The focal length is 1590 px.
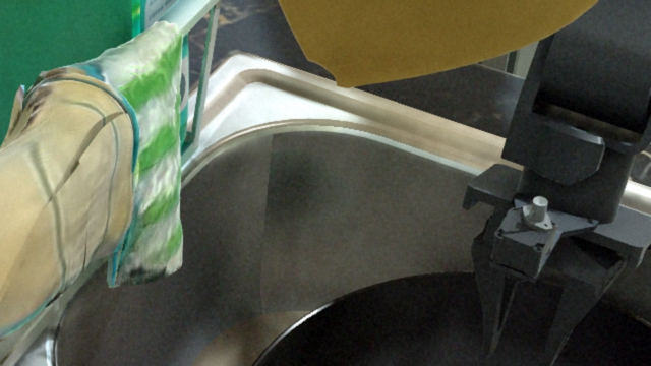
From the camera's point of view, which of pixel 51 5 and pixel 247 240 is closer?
pixel 51 5

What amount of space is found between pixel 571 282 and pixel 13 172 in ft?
1.020

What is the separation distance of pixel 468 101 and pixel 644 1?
0.764ft

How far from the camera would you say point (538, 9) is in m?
0.449

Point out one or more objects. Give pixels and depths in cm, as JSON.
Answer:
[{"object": "green striped cloth", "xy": [143, 248], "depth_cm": 84.4}]

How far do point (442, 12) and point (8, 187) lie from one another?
0.321 m

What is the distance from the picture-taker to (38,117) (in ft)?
2.520

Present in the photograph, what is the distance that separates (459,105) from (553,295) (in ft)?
0.467

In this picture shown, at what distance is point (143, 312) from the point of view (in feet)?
3.233

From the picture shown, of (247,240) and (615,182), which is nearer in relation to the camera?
(615,182)

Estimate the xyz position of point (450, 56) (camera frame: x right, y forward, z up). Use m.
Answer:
(0.037, 0.471, 0.037)

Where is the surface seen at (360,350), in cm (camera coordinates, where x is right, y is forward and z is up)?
(2.3, 103.1, -10.8)

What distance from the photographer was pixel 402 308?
1.035 m

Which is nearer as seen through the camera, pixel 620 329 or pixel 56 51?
pixel 56 51

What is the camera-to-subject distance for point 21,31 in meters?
0.884

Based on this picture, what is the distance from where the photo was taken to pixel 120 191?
0.798 m

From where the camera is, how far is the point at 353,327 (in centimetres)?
102.5

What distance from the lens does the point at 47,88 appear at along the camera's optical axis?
0.790 metres
